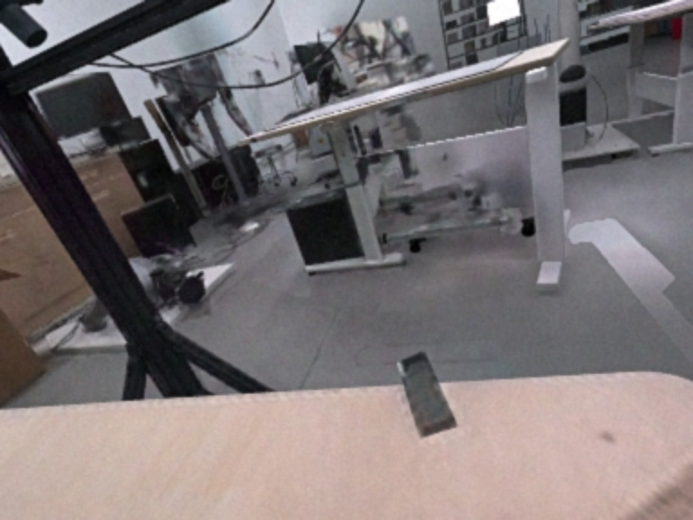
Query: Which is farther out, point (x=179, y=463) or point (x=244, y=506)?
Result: point (x=179, y=463)
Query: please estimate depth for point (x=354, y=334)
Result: 1.350 m
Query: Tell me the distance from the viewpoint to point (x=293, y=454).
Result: 0.215 m
